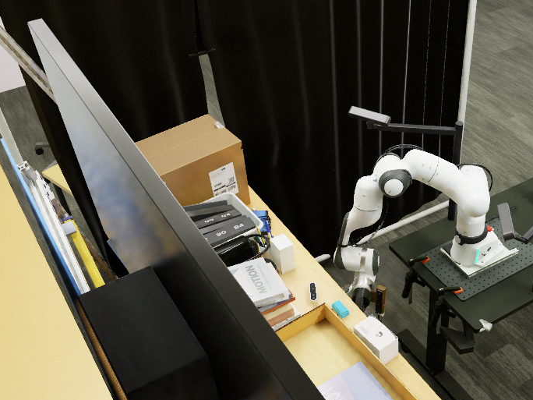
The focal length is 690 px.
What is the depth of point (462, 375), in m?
3.367
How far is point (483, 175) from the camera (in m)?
2.618
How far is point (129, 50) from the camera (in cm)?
263.9
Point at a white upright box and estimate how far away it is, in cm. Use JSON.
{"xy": [283, 257], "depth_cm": 249.4}
